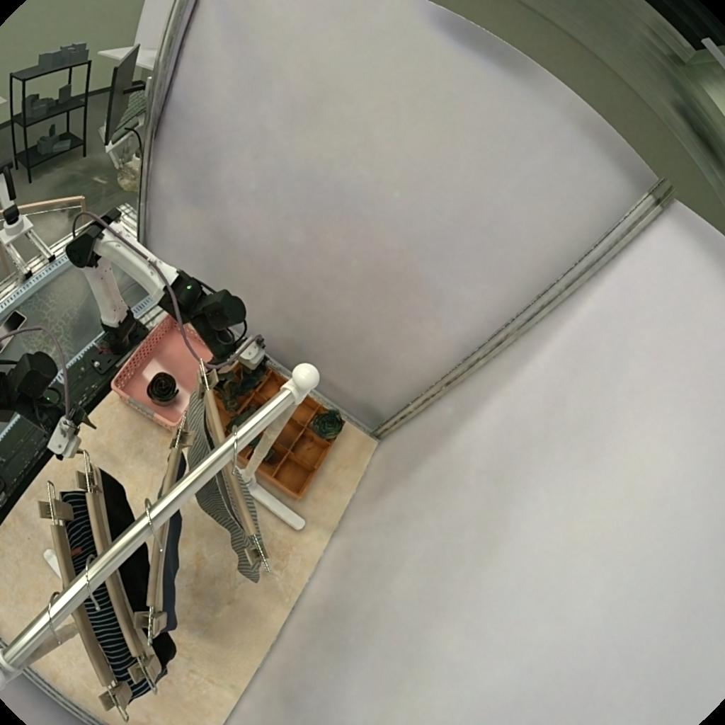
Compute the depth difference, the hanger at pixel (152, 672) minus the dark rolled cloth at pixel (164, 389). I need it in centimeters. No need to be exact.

-54 cm, approximately.

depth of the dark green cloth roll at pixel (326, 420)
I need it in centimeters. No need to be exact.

Maybe 90 cm.

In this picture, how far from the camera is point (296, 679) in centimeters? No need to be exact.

41 cm, roughly.

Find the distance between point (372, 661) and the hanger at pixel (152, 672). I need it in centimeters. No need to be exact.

That's roughly 28 cm.

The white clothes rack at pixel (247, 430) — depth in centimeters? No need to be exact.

Depth: 33 cm.

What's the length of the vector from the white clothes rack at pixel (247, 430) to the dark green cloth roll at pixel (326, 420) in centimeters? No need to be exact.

58 cm

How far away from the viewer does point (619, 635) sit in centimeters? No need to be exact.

13 cm from the camera.

